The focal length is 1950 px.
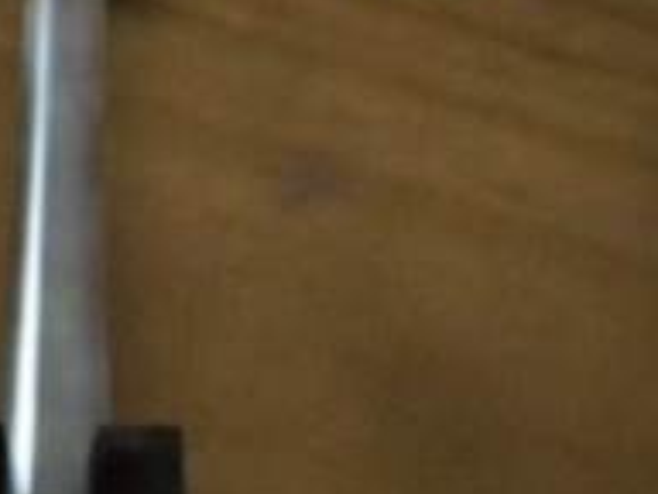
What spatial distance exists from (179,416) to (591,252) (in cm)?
4.8

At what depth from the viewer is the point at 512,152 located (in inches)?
8.46

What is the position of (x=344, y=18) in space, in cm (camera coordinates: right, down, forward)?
(0.2, -2.7, 22.8)

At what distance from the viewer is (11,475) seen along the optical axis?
0.136 m

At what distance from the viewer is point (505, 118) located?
0.219 meters

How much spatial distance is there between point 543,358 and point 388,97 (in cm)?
3.9

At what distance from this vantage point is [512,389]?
0.631 feet

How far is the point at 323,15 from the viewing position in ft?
0.750

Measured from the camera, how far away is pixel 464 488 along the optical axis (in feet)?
0.603

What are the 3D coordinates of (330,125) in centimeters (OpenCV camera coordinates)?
(0.0, -1.3, 21.6)

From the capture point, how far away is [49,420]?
13.9 cm

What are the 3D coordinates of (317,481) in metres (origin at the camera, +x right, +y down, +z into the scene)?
(-0.001, 0.022, 0.183)

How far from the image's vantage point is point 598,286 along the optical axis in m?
0.202

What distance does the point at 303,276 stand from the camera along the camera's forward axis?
20.0 cm
